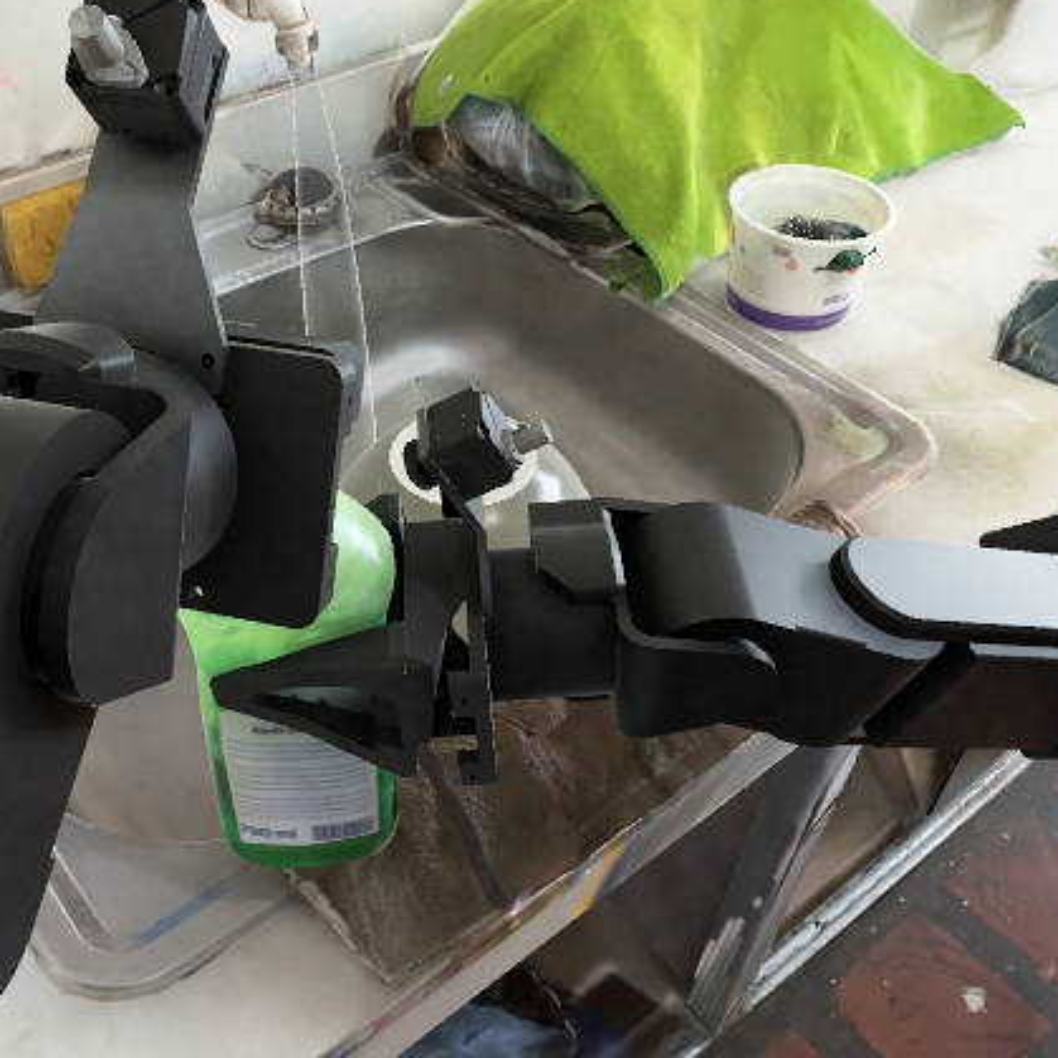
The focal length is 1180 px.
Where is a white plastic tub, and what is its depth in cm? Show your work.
Position in the image: (763, 263)
Opposite edges: (729, 246), (873, 253)
Apparent span = √((873 - 729)² + (253 - 246)²) = 144 px
Actual span ≈ 9.8 cm
Distance = focal length × actual span / apparent span = 1180 × 9.8 / 144 = 80.3 cm
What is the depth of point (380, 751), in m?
0.430
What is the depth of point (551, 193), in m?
0.959
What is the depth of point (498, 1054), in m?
1.137
